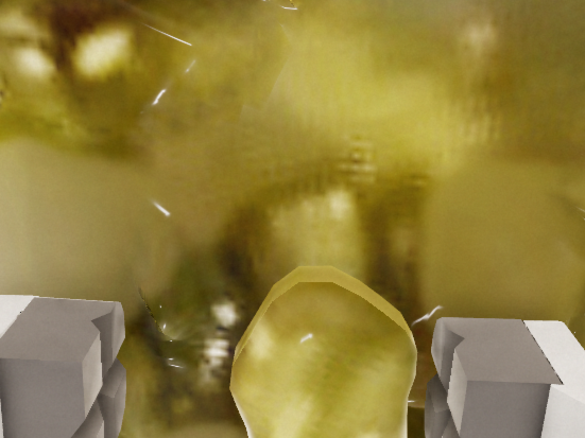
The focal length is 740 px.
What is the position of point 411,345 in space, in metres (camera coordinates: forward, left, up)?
(0.090, -0.014, -0.015)

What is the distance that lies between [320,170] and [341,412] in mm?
30

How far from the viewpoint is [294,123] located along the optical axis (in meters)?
0.089

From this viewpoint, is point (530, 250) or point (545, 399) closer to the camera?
point (545, 399)

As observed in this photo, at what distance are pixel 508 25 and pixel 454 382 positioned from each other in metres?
0.041

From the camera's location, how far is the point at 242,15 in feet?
0.277

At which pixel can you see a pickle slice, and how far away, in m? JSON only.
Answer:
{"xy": [293, 386], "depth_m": 0.089}

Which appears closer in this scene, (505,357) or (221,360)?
(505,357)

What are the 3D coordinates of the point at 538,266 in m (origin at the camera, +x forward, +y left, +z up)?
(0.093, -0.031, -0.006)

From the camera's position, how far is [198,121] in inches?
3.50

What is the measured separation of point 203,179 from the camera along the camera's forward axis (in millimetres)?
91

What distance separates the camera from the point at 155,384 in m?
0.101

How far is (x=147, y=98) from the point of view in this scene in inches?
3.33

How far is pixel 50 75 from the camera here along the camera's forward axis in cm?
8.5

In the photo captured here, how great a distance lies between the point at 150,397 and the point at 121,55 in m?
0.047

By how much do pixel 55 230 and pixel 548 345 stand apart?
61 mm

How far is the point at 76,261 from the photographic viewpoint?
0.095 m
